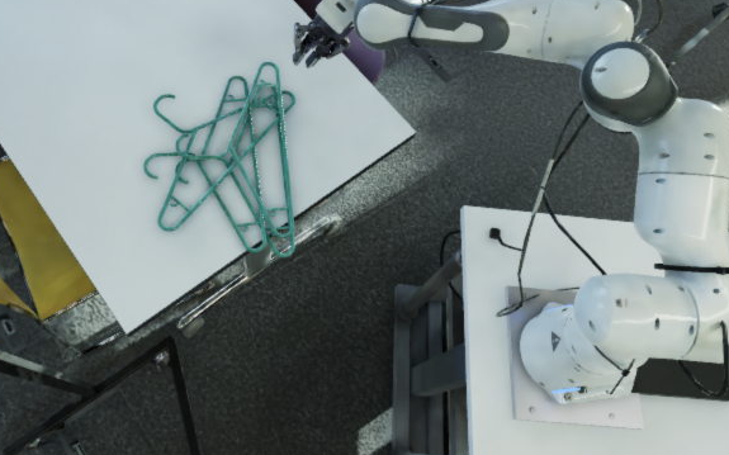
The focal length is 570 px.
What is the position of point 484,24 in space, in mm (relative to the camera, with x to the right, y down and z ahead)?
(181, -309, 853)

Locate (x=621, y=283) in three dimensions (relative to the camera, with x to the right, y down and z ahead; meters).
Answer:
(0.337, 0.071, 0.781)

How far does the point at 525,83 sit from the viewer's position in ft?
7.695

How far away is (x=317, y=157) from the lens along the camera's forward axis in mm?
1234

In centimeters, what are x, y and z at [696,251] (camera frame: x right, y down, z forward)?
(42.9, 2.8, 77.2)

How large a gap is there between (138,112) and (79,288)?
1.566 feet

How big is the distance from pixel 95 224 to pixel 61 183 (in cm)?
11.9

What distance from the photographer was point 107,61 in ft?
4.020

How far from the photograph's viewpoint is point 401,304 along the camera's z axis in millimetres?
1828

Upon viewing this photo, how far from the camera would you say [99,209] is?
110.8cm

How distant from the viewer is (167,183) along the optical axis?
1153 mm

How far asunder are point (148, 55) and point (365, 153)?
549 mm

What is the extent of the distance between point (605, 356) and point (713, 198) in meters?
0.273

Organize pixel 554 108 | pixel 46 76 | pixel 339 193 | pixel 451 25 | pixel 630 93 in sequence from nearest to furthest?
pixel 630 93 < pixel 451 25 < pixel 46 76 < pixel 339 193 < pixel 554 108

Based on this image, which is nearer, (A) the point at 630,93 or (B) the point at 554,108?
(A) the point at 630,93

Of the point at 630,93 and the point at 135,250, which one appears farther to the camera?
the point at 135,250

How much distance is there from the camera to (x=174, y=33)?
1.282m

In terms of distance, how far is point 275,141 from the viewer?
1.230m

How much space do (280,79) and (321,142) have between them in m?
0.188

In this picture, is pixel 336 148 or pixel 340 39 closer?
pixel 340 39

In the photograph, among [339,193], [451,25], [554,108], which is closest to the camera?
[451,25]

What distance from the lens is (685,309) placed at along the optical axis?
76.8 centimetres

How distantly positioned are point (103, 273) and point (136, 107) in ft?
1.233
